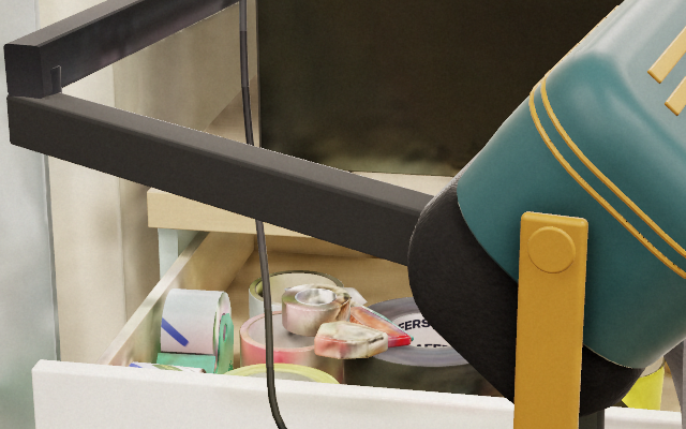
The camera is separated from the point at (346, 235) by 0.77 m.
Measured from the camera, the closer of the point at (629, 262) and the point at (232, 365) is the point at (629, 262).
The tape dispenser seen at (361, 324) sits 1.67 m from the camera.
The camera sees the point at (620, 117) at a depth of 0.60 m.
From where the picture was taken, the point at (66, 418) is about 1.49 m away.
